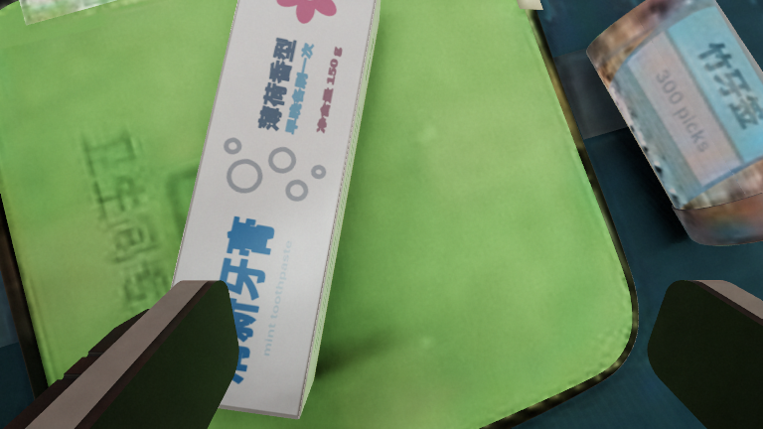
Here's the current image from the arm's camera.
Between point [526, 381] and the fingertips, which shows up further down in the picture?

point [526, 381]

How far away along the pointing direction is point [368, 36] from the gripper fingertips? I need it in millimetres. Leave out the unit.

99

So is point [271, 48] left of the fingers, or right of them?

left

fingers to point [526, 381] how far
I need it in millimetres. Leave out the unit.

134

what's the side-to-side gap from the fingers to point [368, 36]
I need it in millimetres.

19 left

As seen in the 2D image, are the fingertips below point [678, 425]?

no

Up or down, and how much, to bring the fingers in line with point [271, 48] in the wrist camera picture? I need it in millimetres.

59 up

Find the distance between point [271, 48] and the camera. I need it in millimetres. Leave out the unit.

139

